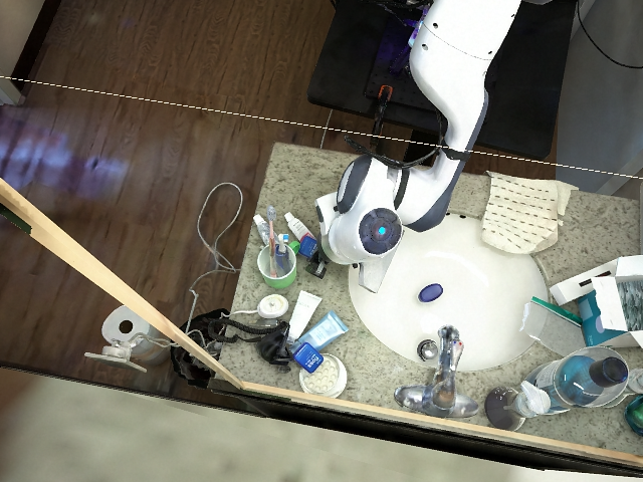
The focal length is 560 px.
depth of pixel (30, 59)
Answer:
2.37 m.
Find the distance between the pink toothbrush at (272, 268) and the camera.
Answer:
1.13 m.
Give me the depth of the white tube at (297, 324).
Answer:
1.11 m.
